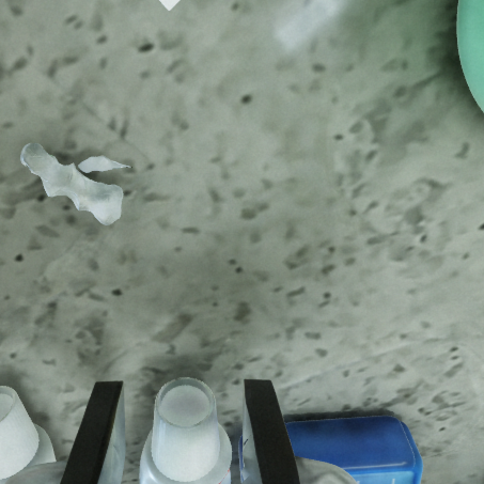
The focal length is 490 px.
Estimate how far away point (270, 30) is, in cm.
9.7
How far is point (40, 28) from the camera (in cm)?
9.7
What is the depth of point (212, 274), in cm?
12.5
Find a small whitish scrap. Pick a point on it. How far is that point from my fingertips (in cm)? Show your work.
Where the fingertips would meet: at (184, 414), depth ≈ 12.6 cm
Small whitish scrap: at (107, 206), depth ≈ 11.0 cm
Ahead = object depth - fingertip depth = 11.0 - 12.6 = -1.6 cm
Right of the fingertips ≈ -1.7 cm
Down from the fingertips ≈ -5.4 cm
Total distance = sqrt(ahead^2 + right^2 + down^2) = sqrt((-1.6)^2 + (-1.7)^2 + (-5.4)^2) = 5.9 cm
